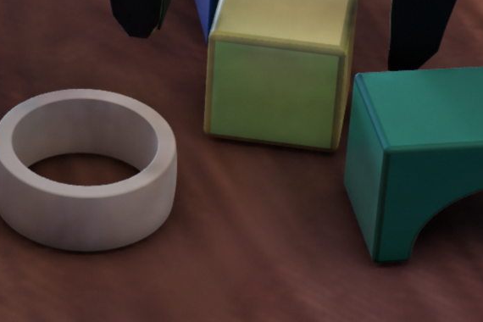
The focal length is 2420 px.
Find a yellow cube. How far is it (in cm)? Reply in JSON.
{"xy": [290, 69], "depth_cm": 54.5}
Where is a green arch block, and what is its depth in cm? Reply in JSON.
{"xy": [470, 110], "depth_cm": 51.9}
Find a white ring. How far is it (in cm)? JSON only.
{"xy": [58, 114], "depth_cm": 54.4}
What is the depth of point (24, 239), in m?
0.524
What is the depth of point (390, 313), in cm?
50.9
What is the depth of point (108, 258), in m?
0.520
